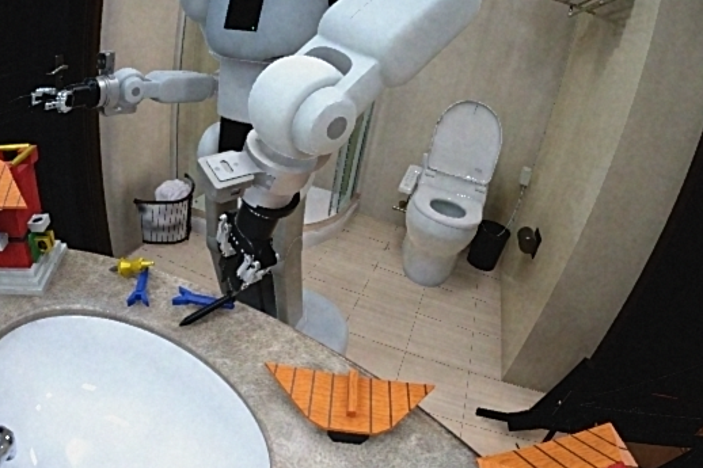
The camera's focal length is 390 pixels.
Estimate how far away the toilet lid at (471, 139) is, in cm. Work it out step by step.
Actual size ~ 38.5 cm
Endpoints: (434, 128), (499, 149)
Apparent size = sqrt((499 - 434)**2 + (149 - 128)**2) = 68 px
Distance from the camera = focal length * actual size / apparent size = 390 * 38.5 / 68 = 220.8 cm
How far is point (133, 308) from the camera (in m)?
0.517
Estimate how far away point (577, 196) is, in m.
1.375
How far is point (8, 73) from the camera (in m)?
0.909
